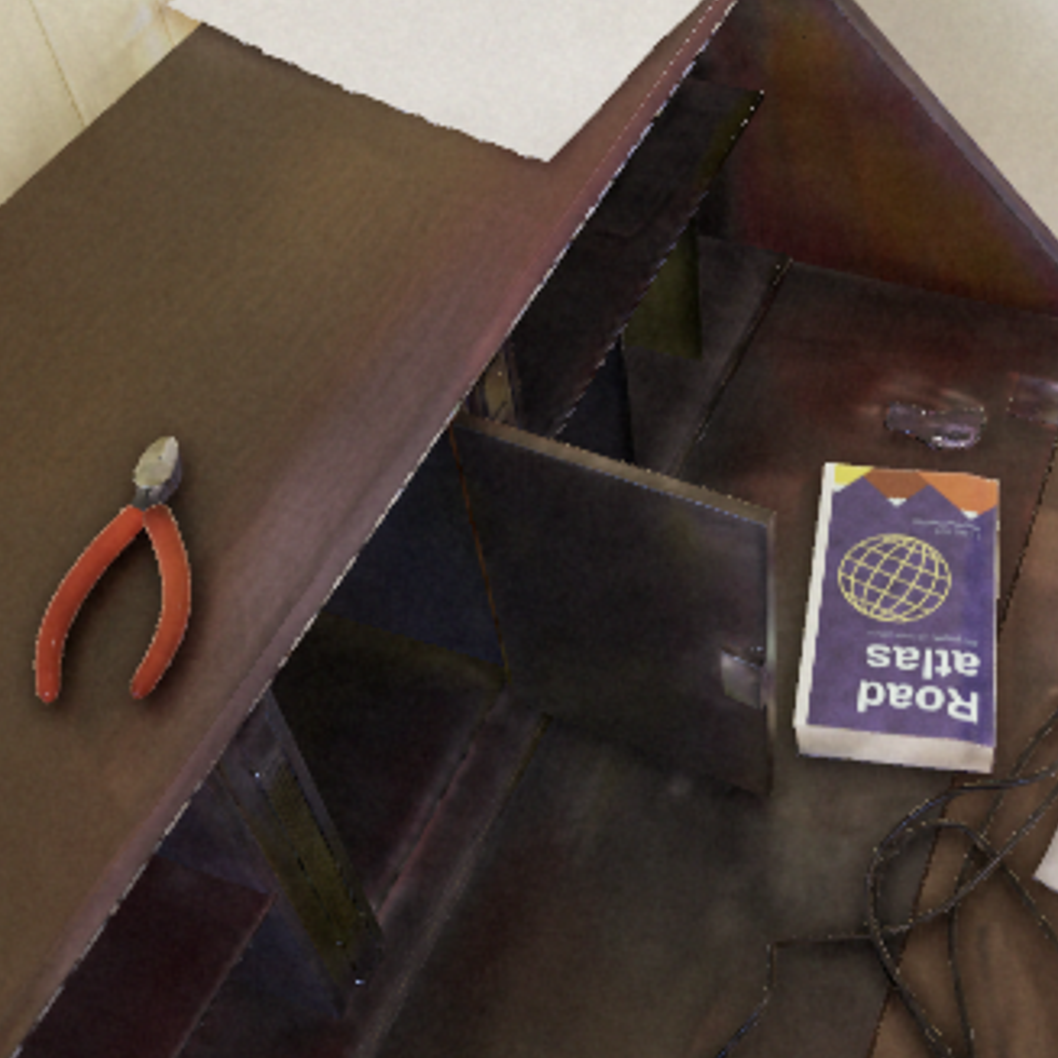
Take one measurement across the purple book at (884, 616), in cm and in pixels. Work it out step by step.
True span ~ 10.4 cm
Opposite edges: (809, 610), (996, 625)
Apparent span = sqrt((996 - 809)**2 + (625 - 610)**2) = 188 px
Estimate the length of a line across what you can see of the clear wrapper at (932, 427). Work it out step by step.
True span ~ 6.4 cm
Opposite edges: (883, 424), (983, 432)
Apparent span = sqrt((983 - 883)**2 + (432 - 424)**2) = 100 px
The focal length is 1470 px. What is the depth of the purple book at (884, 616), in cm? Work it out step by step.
Distance from the camera = focal length * true span / apparent span = 1470 * 10.4 / 188 = 81.3 cm
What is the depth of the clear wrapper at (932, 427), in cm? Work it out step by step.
Distance from the camera = focal length * true span / apparent span = 1470 * 6.4 / 100 = 94.1 cm
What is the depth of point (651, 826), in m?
0.768
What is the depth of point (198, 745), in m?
0.510
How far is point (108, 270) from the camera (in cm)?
67.9
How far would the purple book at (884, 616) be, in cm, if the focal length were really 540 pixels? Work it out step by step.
Distance from the camera = focal length * true span / apparent span = 540 * 10.4 / 188 = 29.9 cm
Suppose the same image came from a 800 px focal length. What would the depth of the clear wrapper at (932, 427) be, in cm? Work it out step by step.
Distance from the camera = focal length * true span / apparent span = 800 * 6.4 / 100 = 51.2 cm
